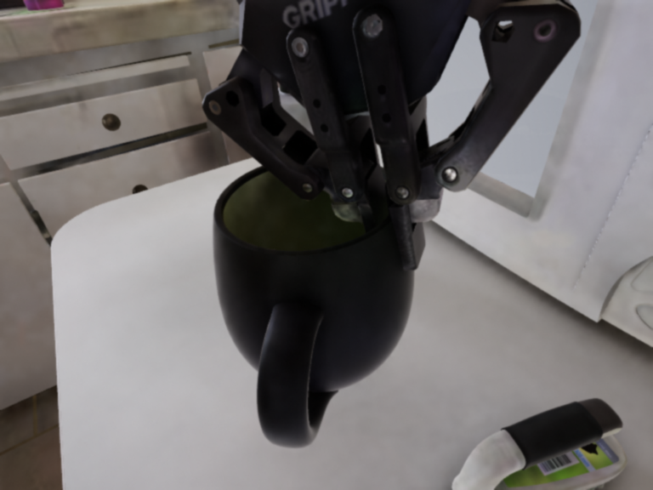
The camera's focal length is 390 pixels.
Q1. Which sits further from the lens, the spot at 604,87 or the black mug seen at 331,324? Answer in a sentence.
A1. The spot at 604,87 is farther.

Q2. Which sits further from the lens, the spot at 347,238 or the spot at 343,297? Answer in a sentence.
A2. The spot at 347,238 is farther.

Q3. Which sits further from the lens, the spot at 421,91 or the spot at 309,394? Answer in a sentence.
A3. The spot at 309,394 is farther.

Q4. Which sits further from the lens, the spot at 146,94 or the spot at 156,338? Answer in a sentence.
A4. The spot at 146,94 is farther.

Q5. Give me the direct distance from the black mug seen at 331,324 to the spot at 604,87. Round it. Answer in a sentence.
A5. It's about 10 in.

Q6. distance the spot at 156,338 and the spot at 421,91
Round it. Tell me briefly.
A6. Around 13 in, point to point.

